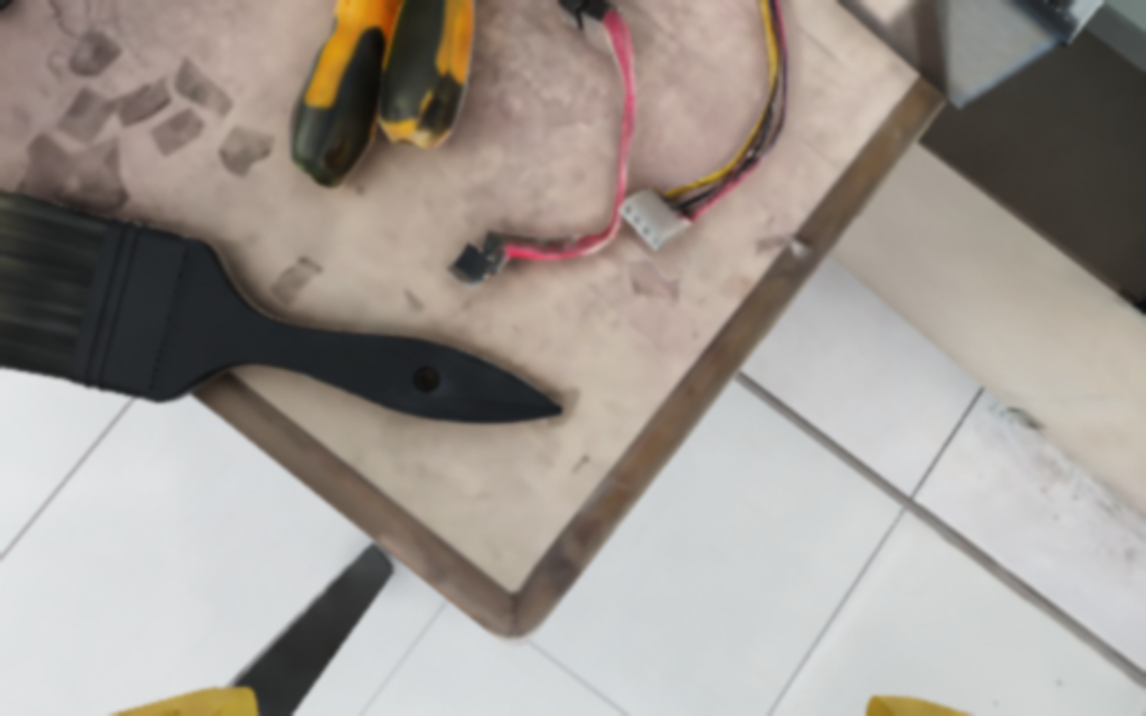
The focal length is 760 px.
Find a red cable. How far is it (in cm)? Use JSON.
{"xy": [614, 39], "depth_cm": 27.0}
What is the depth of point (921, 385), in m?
0.939
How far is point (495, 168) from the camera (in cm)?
29.5
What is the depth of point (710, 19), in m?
0.302
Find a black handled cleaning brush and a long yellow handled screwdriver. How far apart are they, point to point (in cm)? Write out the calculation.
Black handled cleaning brush: at (66, 307), depth ≈ 27.2 cm
Long yellow handled screwdriver: at (437, 77), depth ≈ 26.4 cm
Difference in the image plane ≈ 15.7 cm
Depth difference = 27.2 − 26.4 = 0.8 cm
Total distance = √(difference in the image plane² + depth difference²) = √(15.7² + 0.8²) = 15.7 cm
